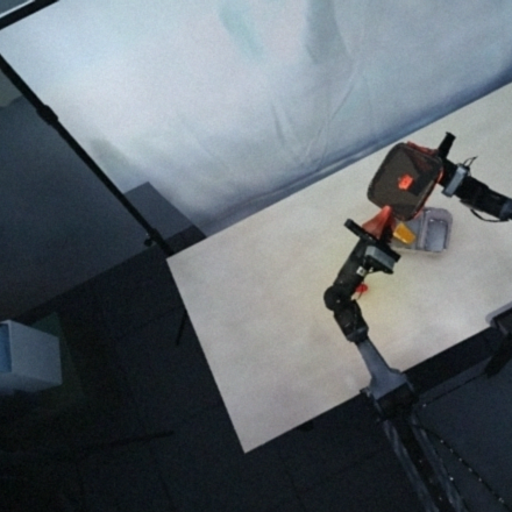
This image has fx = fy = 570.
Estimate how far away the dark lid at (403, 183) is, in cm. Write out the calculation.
Actual size ≈ 14.4 cm
Opposite edges: (389, 207), (423, 150)
Size in pixels = √((423 - 389)² + (207 - 150)²) = 66 px
Depth = focal length × actual size / size in pixels = 570 × 14.4 / 66 = 124.4 cm
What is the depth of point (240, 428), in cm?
172.3
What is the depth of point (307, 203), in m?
1.928
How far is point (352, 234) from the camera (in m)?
1.872
